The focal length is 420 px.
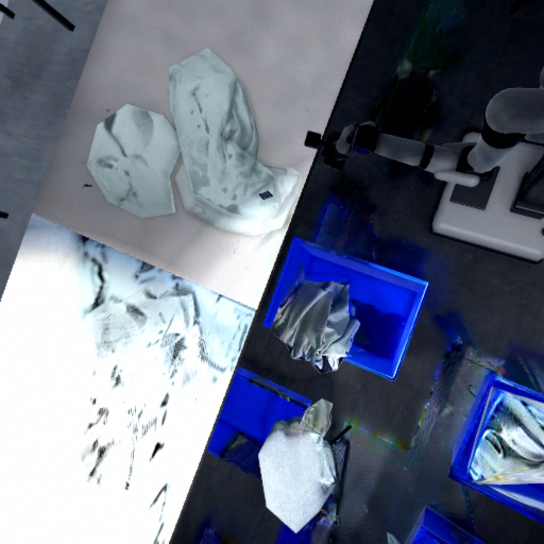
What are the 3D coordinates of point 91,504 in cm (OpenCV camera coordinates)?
(-70.2, 90.5, 164.0)

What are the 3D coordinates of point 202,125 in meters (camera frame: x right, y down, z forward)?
(-0.266, -0.558, 1.605)

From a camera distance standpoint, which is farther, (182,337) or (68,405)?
(68,405)

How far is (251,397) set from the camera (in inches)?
89.99

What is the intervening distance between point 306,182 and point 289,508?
1290 mm

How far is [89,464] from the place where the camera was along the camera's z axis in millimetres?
1632

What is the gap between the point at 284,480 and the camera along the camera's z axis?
1705 millimetres

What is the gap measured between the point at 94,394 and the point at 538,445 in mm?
1763

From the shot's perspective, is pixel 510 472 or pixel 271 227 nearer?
pixel 271 227

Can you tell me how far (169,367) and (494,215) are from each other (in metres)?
1.49

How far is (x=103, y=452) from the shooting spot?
63.90 inches

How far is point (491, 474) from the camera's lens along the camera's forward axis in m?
1.66

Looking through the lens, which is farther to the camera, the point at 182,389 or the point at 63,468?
the point at 63,468

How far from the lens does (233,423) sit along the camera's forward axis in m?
2.31

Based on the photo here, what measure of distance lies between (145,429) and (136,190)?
0.95 metres

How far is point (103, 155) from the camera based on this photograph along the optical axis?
1.81 meters

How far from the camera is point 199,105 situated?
163.6cm
